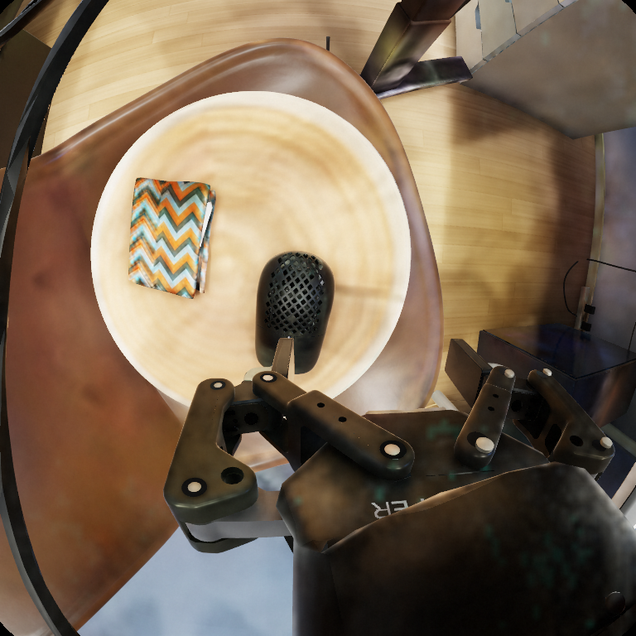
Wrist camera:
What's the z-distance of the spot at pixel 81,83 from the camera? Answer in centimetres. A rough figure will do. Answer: 55 centimeters
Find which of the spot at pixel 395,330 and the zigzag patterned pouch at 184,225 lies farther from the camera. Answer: the spot at pixel 395,330
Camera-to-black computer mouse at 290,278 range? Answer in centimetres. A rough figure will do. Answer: 24 centimeters
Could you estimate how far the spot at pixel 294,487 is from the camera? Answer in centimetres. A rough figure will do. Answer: 7 centimeters
